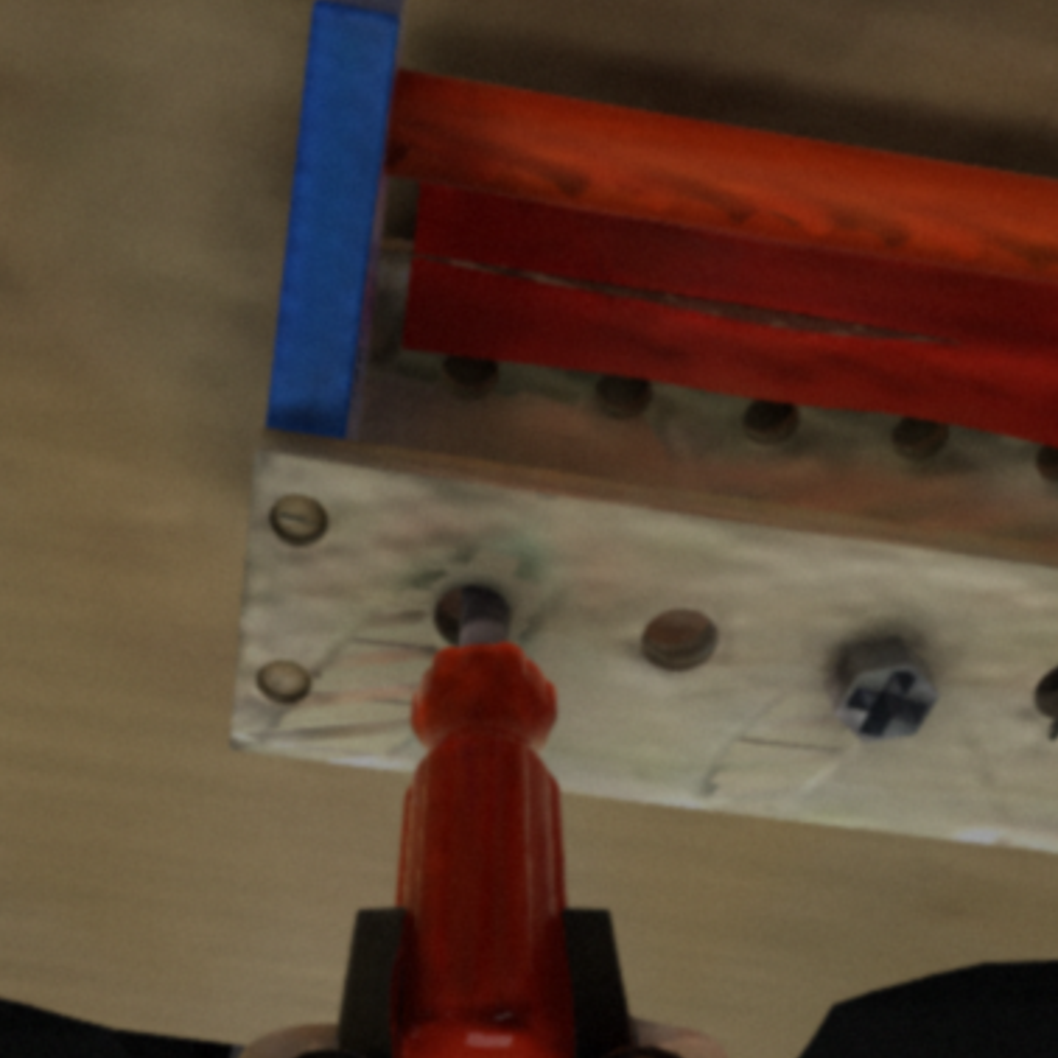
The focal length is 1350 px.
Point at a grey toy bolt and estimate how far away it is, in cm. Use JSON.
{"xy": [866, 678], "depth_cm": 25.3}
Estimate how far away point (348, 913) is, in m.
0.479
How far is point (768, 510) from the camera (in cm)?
25.1
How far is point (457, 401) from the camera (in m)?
0.352
